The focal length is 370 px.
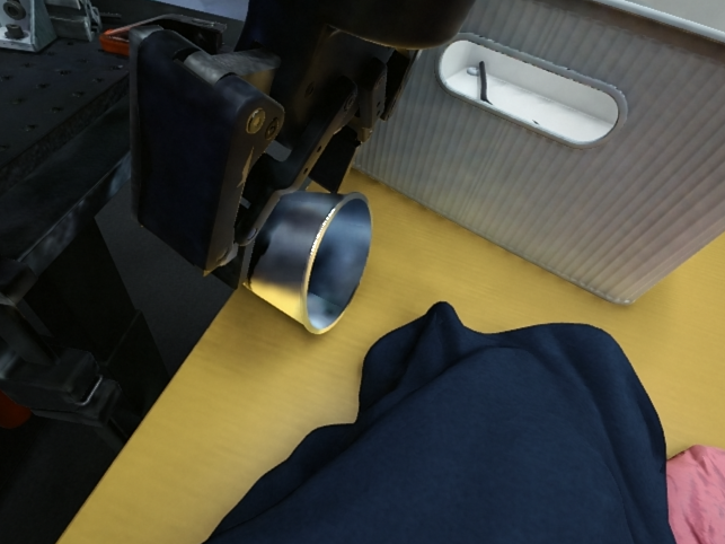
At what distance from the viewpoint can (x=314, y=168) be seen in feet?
0.74

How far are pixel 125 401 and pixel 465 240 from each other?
1.498 ft

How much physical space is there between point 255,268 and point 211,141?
0.349 feet

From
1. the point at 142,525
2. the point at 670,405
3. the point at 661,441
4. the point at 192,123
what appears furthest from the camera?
the point at 670,405

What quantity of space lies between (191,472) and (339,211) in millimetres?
154

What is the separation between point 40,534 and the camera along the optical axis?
66.2 cm

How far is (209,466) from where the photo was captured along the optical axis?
16.1 cm

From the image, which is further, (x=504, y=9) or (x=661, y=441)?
(x=504, y=9)

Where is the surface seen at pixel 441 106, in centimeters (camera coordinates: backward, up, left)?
(-26.1, 11.3, -5.3)

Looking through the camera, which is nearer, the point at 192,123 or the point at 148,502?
the point at 192,123

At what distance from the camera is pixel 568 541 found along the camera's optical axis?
9.3 centimetres

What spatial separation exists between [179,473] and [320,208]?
135 millimetres

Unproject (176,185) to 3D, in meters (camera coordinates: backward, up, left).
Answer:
(-0.099, 0.023, 0.051)

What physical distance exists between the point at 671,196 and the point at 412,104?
16.8 centimetres

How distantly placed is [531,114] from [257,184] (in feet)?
1.46

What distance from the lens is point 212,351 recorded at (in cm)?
19.8

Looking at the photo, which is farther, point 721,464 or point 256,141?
point 721,464

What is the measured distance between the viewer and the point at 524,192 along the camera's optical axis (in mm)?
267

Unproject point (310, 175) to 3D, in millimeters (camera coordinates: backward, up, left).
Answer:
(-229, 59, 33)

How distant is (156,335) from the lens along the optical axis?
0.97 m

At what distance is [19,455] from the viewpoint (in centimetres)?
70.2

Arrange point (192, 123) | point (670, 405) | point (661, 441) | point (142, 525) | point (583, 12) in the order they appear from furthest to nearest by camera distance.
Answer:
point (670, 405) > point (583, 12) > point (661, 441) > point (142, 525) > point (192, 123)

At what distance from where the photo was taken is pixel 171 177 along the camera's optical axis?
0.10m
